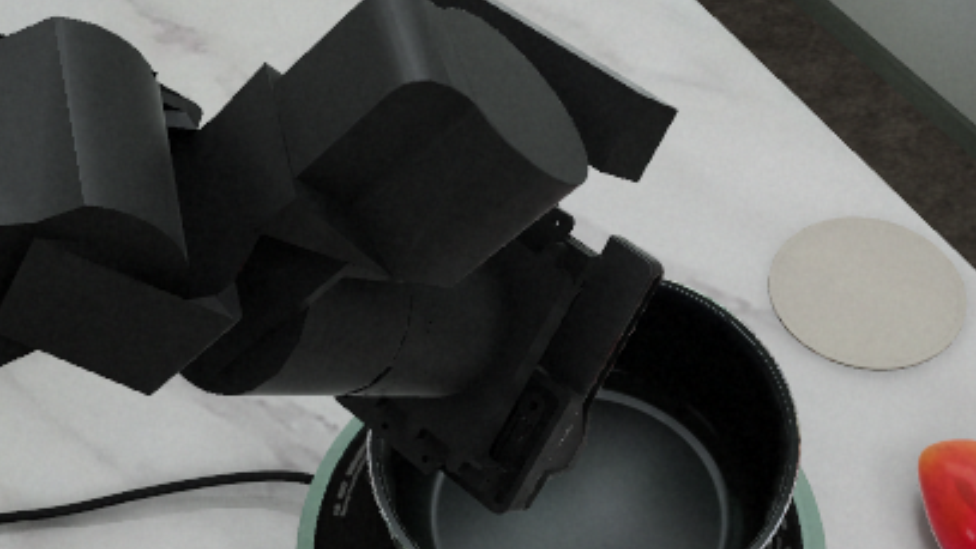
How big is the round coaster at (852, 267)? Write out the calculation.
Physical size ~ 12.2 cm
Opposite edges: (772, 262), (961, 325)
Size in the image = sqrt((961 - 772)**2 + (325 - 262)**2) = 199 px
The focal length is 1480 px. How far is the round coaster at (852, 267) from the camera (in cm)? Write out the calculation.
Distance = focal length * physical size / size in the image = 1480 * 12.2 / 199 = 90.7 cm
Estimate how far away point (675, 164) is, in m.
0.992
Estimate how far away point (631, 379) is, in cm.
78.9
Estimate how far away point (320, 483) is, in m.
0.761
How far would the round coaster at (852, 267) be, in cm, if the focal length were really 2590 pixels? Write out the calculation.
Distance = focal length * physical size / size in the image = 2590 * 12.2 / 199 = 158.8 cm
